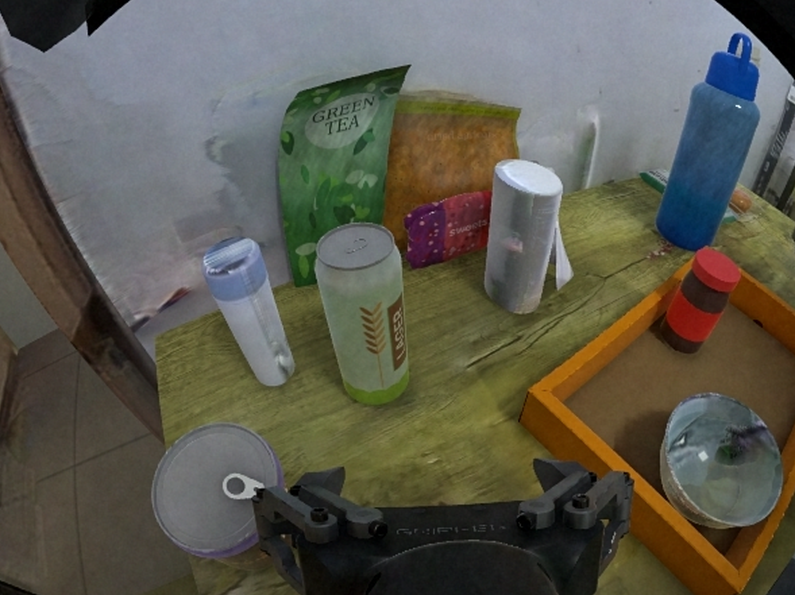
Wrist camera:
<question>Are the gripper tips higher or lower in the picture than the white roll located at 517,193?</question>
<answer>lower</answer>
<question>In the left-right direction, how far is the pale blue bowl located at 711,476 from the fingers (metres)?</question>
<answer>0.256m to the right</answer>
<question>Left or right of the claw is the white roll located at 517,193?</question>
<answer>right</answer>
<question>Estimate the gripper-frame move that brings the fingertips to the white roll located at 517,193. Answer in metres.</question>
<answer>0.078m to the right; 0.199m up; 0.140m forward</answer>
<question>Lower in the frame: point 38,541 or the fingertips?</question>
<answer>point 38,541</answer>
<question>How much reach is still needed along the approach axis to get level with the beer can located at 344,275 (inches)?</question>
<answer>2.0in</answer>
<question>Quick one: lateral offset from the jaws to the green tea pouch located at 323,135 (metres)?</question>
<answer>0.109m to the left</answer>
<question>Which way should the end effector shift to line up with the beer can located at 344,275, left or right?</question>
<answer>left</answer>
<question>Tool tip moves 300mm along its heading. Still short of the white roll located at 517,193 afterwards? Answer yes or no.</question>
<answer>no</answer>
